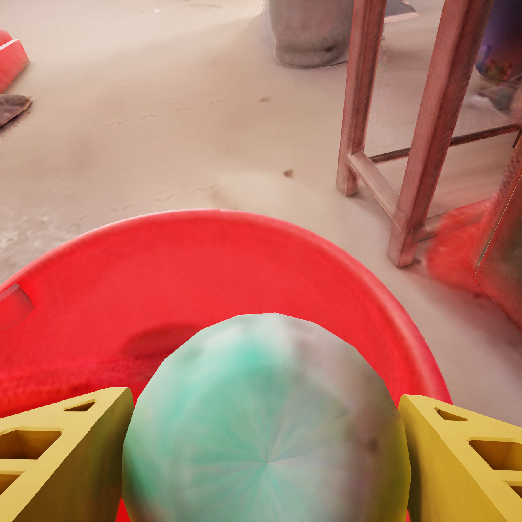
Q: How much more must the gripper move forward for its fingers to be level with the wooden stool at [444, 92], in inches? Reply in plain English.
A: 15 inches.
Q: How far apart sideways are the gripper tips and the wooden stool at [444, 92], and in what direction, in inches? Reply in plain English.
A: Maybe 7 inches to the right.
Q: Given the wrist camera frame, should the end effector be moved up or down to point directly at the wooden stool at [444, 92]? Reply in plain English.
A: In the picture, up.
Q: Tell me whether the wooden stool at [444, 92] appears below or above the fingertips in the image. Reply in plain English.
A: In the image, the wooden stool at [444, 92] is above the fingertips.
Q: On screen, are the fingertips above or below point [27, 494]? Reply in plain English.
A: The fingertips appear above point [27, 494] in the photo.
